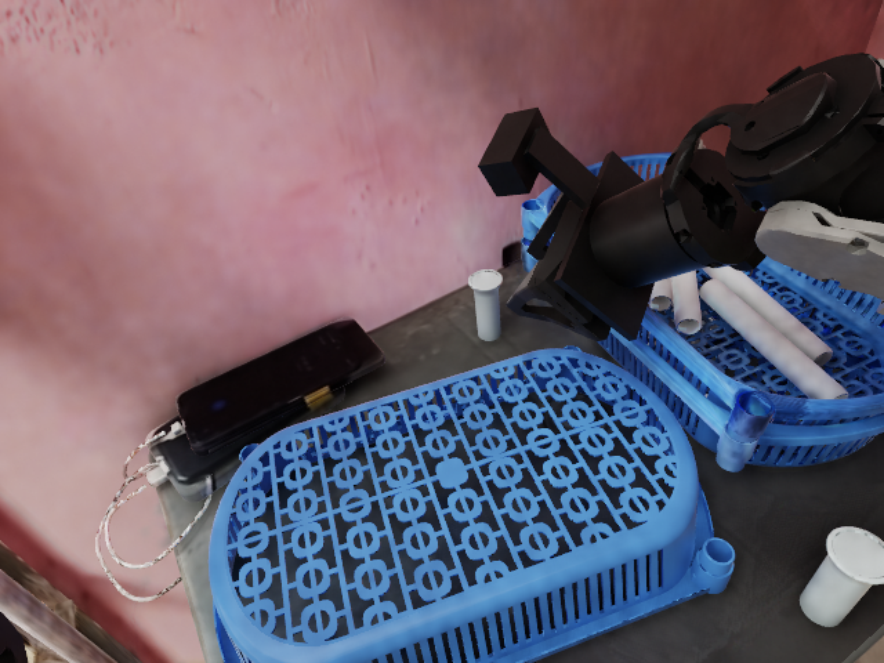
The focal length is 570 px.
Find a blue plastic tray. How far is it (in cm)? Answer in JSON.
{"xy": [691, 546], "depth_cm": 35.3}
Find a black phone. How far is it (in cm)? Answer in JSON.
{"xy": [299, 359], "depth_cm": 51.9}
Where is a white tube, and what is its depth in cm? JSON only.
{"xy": [688, 287], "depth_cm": 48.3}
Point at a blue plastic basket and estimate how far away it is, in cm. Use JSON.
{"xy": [747, 415], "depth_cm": 34.1}
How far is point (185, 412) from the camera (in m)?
0.485
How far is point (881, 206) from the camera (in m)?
0.229
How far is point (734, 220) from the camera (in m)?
0.299
